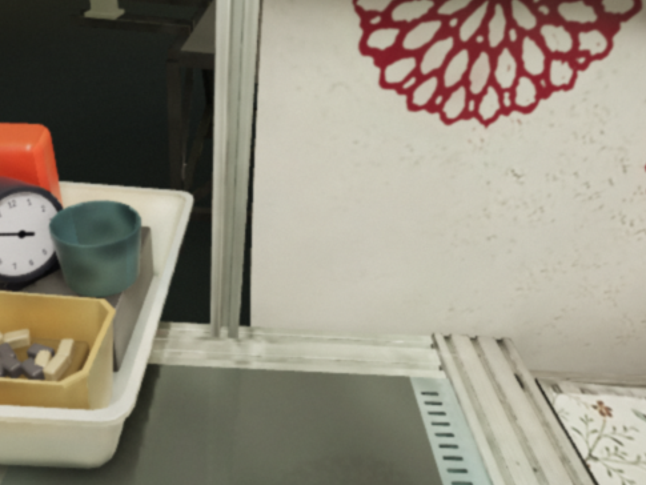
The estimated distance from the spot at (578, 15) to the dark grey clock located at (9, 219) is 46.6 cm.
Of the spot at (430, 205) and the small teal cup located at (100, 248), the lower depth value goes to the small teal cup located at (100, 248).
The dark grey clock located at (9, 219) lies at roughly 37.0 cm from the camera.
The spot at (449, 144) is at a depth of 42.4 cm.
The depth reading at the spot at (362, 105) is 39.8 cm.
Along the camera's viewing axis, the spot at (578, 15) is 37.4 cm out.
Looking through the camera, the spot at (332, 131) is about 40.8 cm away.
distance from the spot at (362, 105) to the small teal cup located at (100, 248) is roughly 24.2 cm
